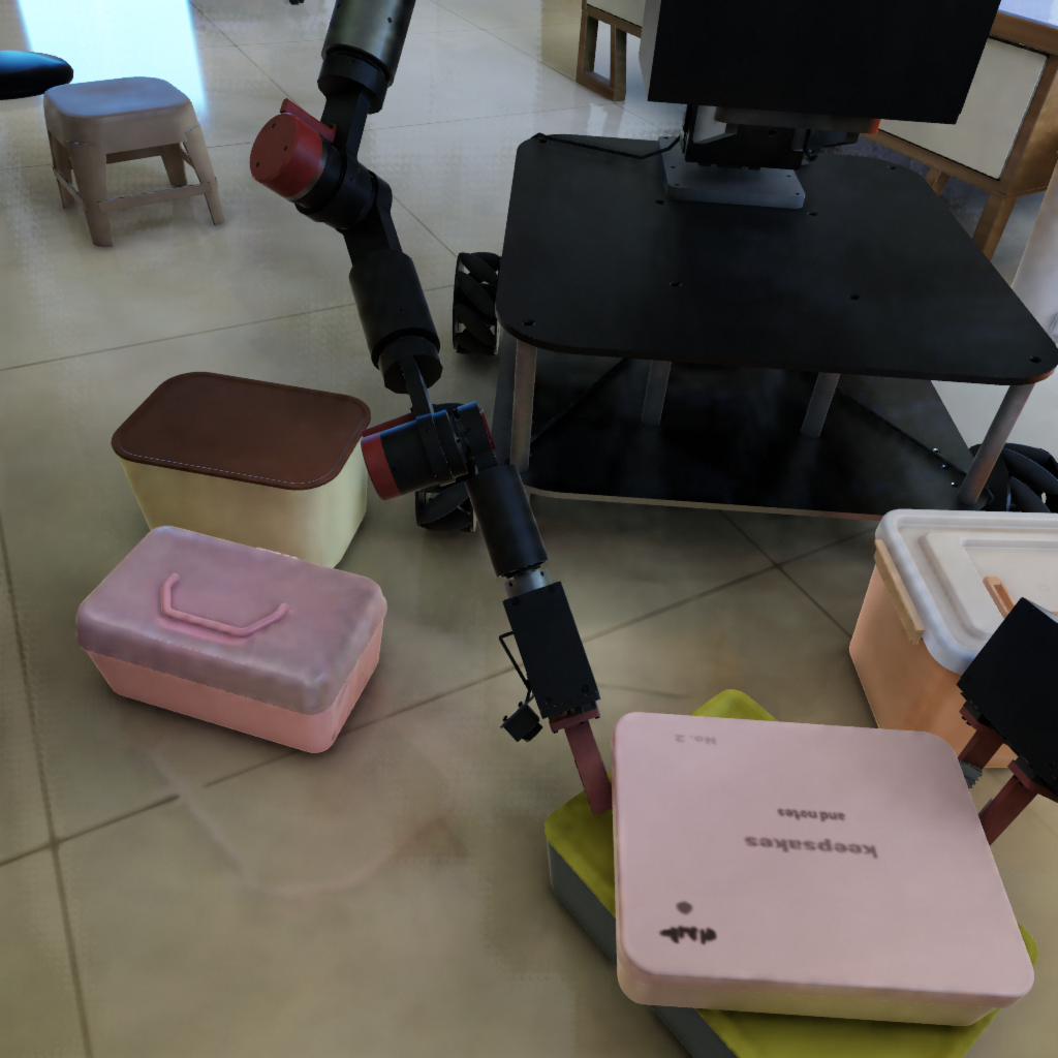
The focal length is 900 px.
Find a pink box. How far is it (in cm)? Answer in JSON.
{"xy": [293, 685], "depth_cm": 76.7}
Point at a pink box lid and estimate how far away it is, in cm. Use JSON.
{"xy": [902, 850], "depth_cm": 62.3}
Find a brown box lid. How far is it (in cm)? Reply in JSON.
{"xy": [265, 435], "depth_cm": 96.8}
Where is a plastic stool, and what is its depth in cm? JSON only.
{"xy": [116, 115], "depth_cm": 149.7}
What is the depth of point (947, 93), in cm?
82.8
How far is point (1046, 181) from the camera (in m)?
1.580
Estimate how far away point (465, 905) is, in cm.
74.1
